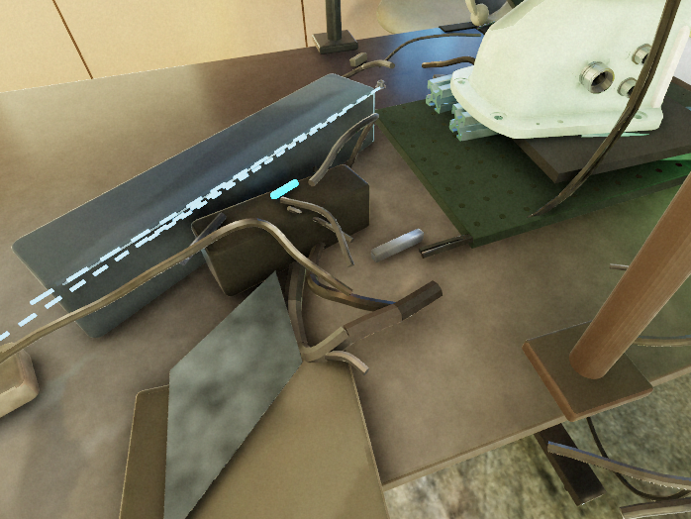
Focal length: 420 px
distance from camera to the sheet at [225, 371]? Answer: About 26.8 cm.
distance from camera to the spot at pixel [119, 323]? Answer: About 31.9 cm.
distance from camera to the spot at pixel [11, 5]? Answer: About 149.1 cm.
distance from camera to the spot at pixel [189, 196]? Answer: About 32.0 cm.
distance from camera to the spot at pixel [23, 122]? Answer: About 52.1 cm.
